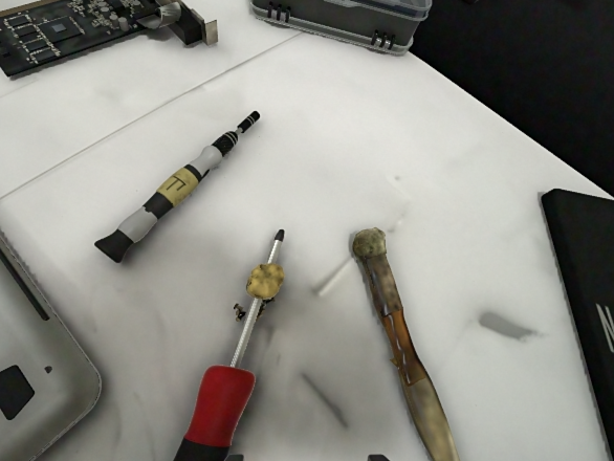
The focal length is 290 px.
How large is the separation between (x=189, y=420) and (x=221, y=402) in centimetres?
3.0

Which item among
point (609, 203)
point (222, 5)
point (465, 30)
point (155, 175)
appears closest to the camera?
point (155, 175)

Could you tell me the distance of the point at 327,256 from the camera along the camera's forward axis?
193 mm

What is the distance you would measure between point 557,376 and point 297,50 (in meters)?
0.31

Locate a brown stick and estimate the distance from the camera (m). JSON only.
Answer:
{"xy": [429, 400], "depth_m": 0.162}

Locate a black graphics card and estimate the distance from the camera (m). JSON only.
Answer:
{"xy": [21, 35], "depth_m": 0.204}

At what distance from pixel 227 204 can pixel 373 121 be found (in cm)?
14.3

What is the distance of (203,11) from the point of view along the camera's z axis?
10.41 inches

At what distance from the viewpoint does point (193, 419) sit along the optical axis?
0.13 m

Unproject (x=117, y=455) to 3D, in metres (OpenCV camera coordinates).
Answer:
(-0.089, 0.104, 0.129)

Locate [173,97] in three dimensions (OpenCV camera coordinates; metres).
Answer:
(-0.104, -0.102, 0.218)

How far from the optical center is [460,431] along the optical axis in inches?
6.64

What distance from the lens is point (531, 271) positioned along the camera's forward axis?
22.2 cm

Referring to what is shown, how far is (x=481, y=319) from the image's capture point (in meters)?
0.20

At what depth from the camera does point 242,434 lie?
14.4cm

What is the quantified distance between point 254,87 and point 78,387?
0.750ft

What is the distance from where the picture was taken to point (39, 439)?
11.4 cm

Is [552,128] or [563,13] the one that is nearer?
[552,128]

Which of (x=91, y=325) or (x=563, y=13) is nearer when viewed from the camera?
(x=91, y=325)
